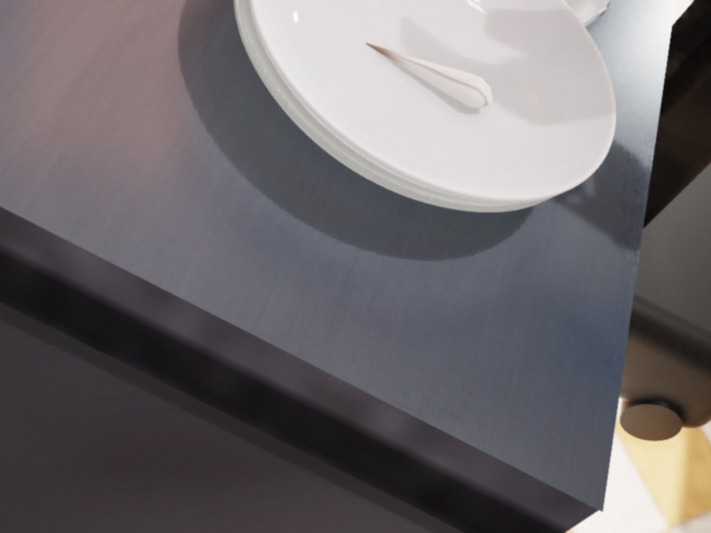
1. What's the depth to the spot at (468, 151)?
The range from the camera to the spot at (468, 151) is 94.0 cm.
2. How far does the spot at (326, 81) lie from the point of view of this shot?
The distance from the camera to the spot at (326, 81) is 91.9 cm.
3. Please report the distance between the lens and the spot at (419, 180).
By my estimate, the spot at (419, 180) is 84.0 cm from the camera.
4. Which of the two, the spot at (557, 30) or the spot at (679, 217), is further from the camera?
Of the two, the spot at (557, 30) and the spot at (679, 217), the farther is the spot at (679, 217).
